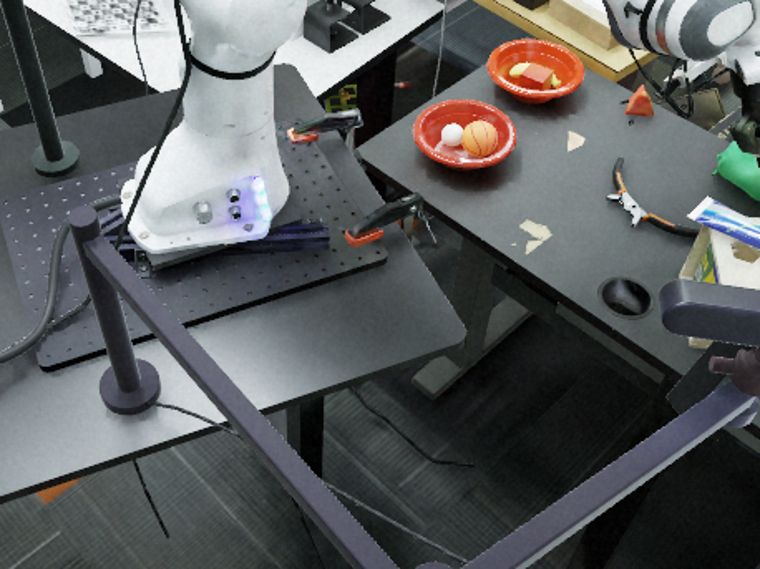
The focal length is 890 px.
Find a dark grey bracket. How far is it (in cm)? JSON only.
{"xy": [326, 35], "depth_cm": 189.1}
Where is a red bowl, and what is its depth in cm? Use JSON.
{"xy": [538, 52], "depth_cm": 170.6}
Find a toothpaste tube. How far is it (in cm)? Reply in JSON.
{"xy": [707, 211], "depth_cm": 126.2}
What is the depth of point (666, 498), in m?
1.93
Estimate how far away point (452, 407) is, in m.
2.09
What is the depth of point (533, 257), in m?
1.41
